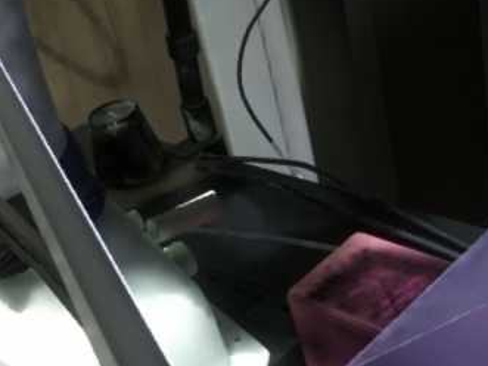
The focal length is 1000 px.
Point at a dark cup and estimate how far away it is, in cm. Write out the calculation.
Pixel: (114, 136)
Edge pixels: (100, 104), (144, 184)
Apparent size = √((144 − 100)² + (184 − 104)²) = 91 px
Physical size ≈ 8.4 cm
Depth = focal length × physical size ÷ apparent size = 1000 × 8.4 ÷ 91 = 92.3 cm
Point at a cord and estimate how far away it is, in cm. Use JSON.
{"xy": [429, 228], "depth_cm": 73.7}
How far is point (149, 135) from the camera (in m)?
0.902
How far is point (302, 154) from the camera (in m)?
1.687
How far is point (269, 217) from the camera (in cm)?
81.6
